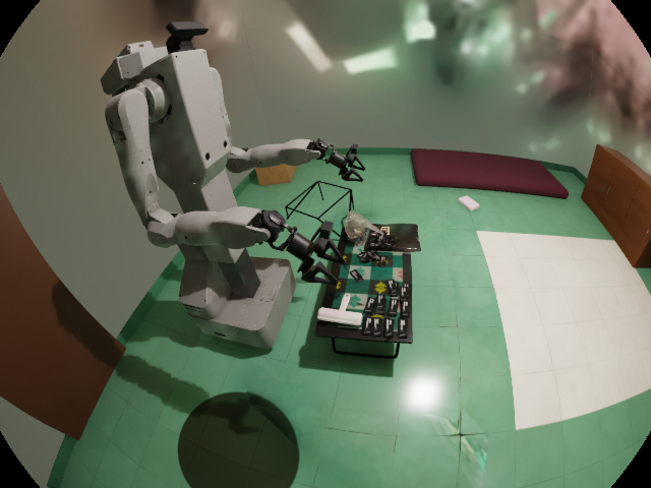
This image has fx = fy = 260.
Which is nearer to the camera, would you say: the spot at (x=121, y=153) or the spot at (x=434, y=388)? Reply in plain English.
Pretty sure it's the spot at (x=121, y=153).
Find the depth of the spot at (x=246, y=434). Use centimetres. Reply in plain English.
95 cm from the camera.
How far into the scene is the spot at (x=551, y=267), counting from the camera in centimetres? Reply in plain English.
140 cm, roughly.
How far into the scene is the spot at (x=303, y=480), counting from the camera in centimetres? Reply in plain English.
Its depth is about 77 cm.
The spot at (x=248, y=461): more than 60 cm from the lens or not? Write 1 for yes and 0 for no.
1
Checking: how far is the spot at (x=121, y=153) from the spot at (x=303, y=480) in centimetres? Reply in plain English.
The distance is about 139 cm.
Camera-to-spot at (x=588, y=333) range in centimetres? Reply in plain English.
Roughly 95 cm from the viewpoint.
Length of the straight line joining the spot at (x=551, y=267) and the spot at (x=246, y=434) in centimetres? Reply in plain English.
~223 cm
